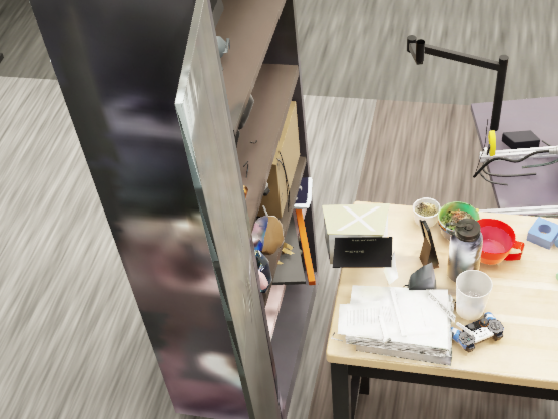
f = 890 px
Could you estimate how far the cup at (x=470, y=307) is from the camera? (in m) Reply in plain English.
Roughly 2.46 m from the viewpoint.
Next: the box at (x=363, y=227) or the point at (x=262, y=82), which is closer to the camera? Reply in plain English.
The box at (x=363, y=227) is closer to the camera.
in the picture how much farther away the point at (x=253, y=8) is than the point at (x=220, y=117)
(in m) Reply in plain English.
Roughly 0.62 m.
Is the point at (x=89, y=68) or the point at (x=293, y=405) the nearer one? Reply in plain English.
The point at (x=89, y=68), I think.
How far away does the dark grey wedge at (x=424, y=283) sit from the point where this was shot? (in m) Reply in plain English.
2.54 m from the camera.
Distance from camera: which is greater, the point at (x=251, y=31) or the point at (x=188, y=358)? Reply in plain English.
The point at (x=188, y=358), by depth.
